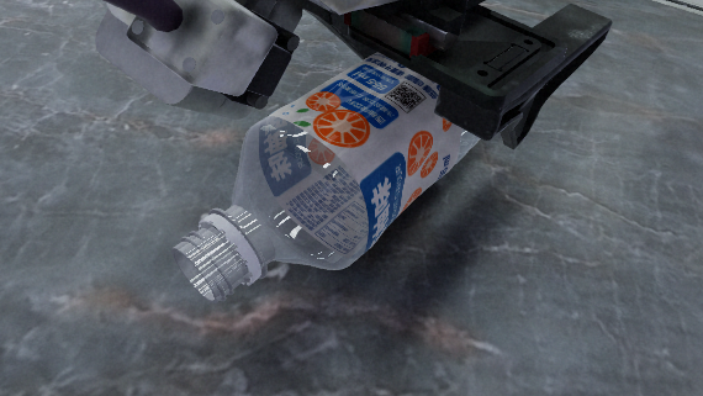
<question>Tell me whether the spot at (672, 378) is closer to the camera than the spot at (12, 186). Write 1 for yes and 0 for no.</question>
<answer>1</answer>
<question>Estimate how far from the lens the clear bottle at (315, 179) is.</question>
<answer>Approx. 18.2 cm.</answer>
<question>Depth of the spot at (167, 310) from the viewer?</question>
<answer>Approx. 22.5 cm.</answer>
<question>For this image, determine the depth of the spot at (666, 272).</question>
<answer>Approx. 22.1 cm.</answer>
